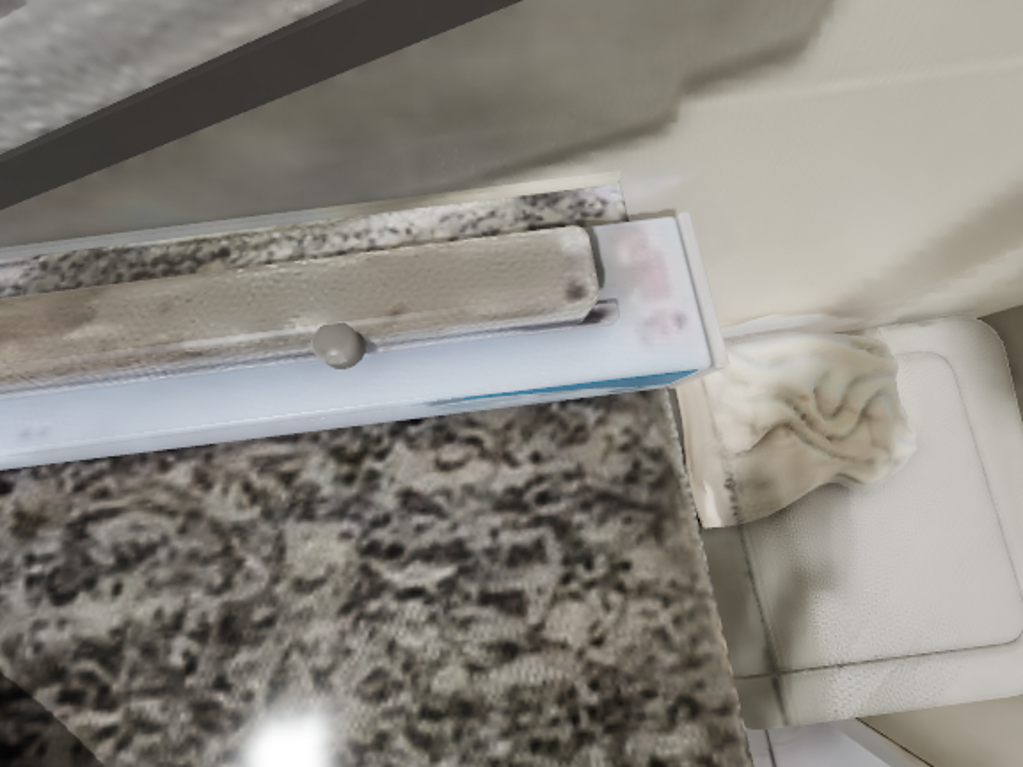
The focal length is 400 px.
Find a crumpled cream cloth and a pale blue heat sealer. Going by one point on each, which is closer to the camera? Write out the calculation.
Crumpled cream cloth: at (840, 386), depth ≈ 34.8 cm
Pale blue heat sealer: at (508, 347), depth ≈ 10.9 cm
Compare the depths: 10.9 < 34.8
Closer: pale blue heat sealer
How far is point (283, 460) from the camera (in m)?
0.132
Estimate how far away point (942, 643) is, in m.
0.354
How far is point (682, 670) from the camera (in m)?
0.116
